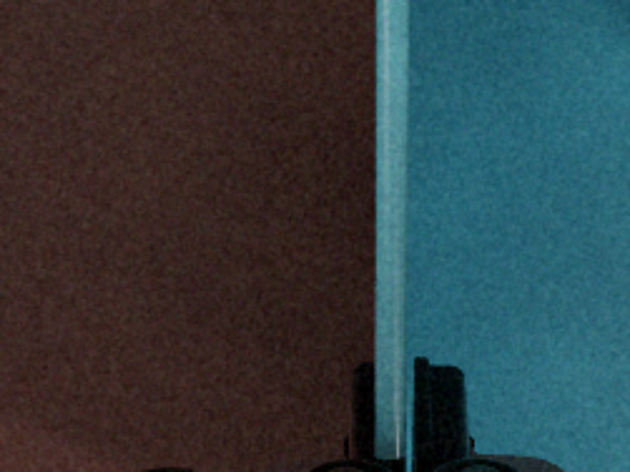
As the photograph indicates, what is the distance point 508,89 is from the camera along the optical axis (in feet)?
0.873

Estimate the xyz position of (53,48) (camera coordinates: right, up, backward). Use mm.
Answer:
(-58, 41, -335)

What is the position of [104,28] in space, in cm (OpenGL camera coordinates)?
(-4.7, 4.6, -33.4)

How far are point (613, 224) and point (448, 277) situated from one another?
0.106ft

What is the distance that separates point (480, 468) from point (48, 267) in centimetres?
19.8

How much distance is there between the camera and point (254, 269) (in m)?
0.351

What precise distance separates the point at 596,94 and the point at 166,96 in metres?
0.111

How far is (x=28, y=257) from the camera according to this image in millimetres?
347

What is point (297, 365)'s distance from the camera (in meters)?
0.358

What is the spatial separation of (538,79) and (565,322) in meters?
0.047

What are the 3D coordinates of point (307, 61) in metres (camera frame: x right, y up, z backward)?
(-0.002, 0.040, -0.339)

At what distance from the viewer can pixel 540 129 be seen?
26.8cm

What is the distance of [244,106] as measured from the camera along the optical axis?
1.118 ft

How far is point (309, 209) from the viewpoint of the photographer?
348 mm

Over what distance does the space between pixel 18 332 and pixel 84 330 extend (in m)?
0.015

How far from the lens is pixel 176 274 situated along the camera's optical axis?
35.0cm

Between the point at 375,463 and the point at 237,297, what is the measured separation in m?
0.183

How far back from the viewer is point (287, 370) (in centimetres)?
35.8
